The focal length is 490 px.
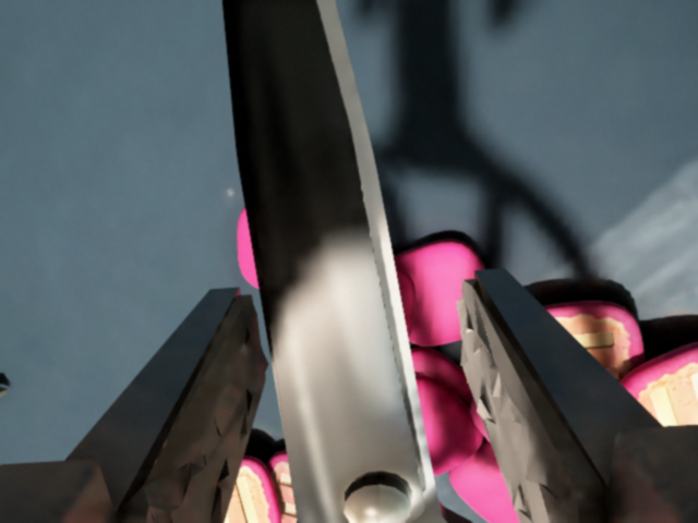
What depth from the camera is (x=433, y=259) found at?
17.5cm

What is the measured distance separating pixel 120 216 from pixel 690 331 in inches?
9.03

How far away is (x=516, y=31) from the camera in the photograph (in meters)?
0.155

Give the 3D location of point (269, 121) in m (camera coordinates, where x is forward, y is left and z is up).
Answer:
(0.052, 0.008, 0.015)

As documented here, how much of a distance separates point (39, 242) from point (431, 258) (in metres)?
0.193

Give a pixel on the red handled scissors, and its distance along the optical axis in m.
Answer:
(356, 357), 0.063 m

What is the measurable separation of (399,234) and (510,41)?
0.075 metres

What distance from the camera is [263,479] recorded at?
21.7cm

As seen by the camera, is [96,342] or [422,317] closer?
[422,317]

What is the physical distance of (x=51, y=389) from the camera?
263 millimetres

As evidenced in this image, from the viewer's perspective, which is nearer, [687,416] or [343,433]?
[343,433]

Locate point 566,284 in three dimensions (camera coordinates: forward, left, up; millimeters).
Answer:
(170, -76, -8)

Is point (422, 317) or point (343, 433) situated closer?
point (343, 433)

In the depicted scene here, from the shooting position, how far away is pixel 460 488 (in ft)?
0.667

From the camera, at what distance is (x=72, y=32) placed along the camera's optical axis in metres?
0.201

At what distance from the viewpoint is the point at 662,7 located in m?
0.142

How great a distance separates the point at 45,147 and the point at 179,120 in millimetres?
74

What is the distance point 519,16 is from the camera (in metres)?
0.154
